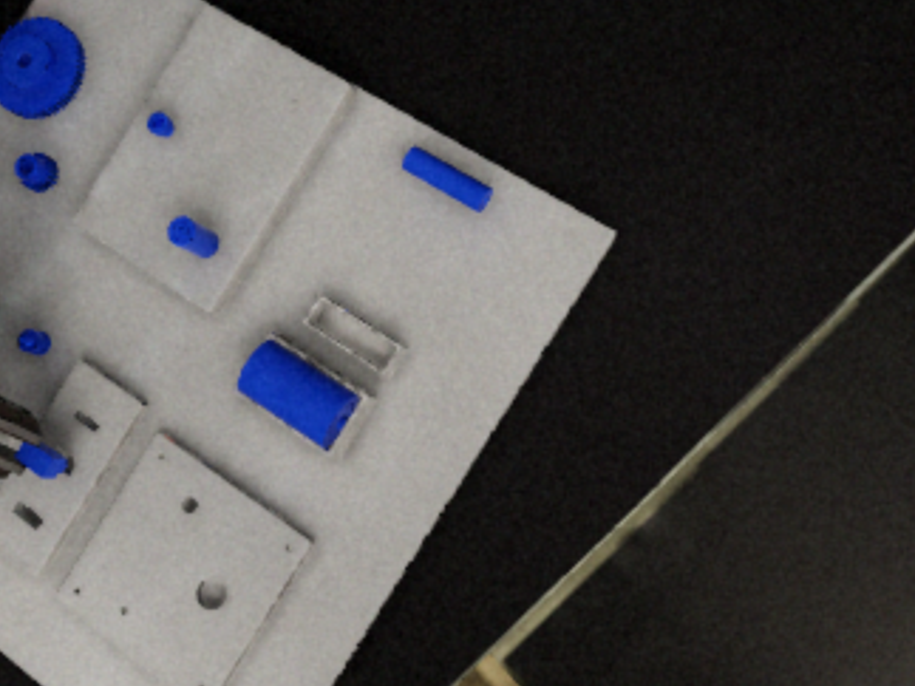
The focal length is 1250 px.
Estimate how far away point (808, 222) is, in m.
0.635
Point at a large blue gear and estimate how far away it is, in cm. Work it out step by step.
Location: (41, 72)
Endpoints: (10, 110), (66, 25)
Apparent size = √((66 - 10)² + (110 - 25)²) = 102 px
Actual size ≈ 6.2 cm
Distance from the camera = focal length × actual size / apparent size = 1250 × 6.2 / 102 = 76.0 cm
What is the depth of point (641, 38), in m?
0.674
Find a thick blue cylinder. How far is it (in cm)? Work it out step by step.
Location: (290, 384)
Endpoints: (247, 360), (345, 424)
Apparent size = √((345 - 247)² + (424 - 360)²) = 117 px
Actual size ≈ 6.2 cm
Distance from the camera = focal length × actual size / apparent size = 1250 × 6.2 / 117 = 66.2 cm
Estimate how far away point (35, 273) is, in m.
0.750
